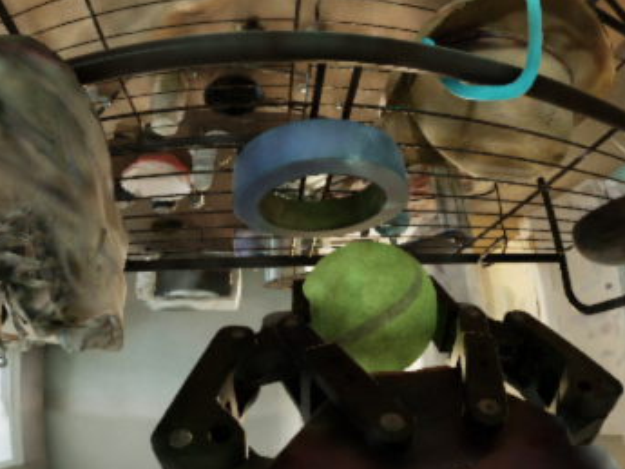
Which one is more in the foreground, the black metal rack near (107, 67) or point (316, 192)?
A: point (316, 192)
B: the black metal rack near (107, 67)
B
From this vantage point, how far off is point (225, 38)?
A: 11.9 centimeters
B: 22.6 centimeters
A
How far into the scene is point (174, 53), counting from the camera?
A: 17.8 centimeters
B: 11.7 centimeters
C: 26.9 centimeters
B
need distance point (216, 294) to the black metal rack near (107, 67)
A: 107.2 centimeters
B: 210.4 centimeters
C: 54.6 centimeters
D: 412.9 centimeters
A
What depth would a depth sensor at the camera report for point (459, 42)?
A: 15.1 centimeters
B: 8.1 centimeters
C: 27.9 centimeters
C
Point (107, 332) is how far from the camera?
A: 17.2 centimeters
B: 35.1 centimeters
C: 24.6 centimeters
C
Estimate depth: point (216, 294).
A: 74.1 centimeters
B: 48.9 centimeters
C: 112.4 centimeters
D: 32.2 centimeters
C
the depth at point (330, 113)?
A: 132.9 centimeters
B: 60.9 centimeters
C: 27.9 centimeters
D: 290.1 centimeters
B
